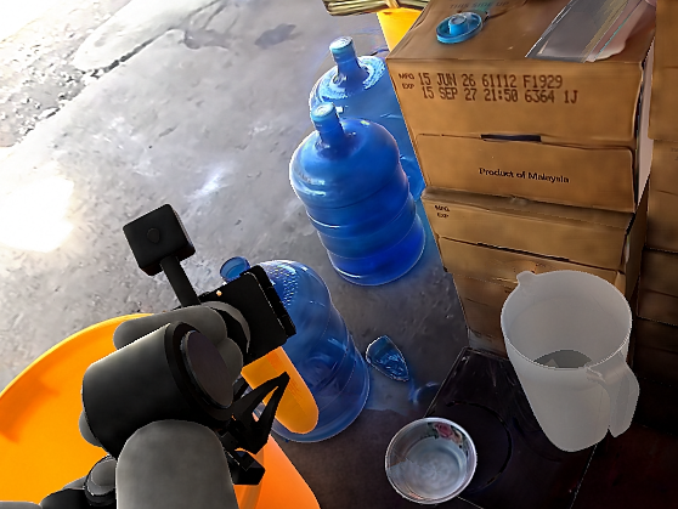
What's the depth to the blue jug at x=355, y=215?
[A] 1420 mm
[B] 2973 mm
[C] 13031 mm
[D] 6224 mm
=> A
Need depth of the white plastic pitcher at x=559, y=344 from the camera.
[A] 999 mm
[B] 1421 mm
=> A
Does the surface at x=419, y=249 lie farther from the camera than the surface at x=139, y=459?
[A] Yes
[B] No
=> A
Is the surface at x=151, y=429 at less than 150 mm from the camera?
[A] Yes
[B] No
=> B
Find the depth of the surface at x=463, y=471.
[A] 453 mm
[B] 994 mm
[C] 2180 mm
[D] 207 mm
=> B
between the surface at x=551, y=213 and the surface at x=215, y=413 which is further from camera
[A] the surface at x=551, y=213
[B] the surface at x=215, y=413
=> A
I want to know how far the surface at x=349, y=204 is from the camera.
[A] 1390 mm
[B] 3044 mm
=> A
